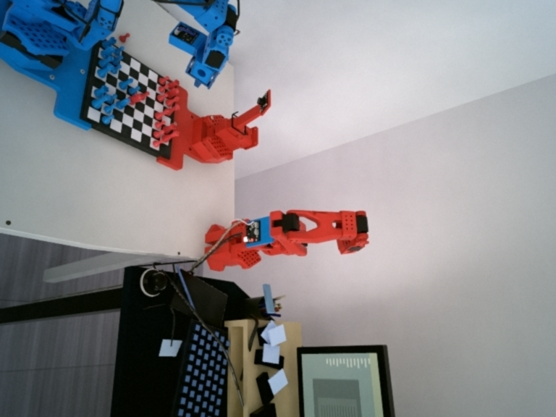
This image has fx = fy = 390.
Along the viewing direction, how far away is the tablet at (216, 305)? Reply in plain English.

The tablet at (216, 305) is at a depth of 0.866 meters.

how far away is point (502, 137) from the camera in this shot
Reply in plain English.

Relative to the camera, point (502, 137) sits at a depth of 1.240 meters.

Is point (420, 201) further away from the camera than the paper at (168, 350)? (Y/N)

Y.

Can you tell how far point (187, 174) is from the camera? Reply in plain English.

Relative to the camera, point (187, 174) sits at a depth of 0.876 meters.

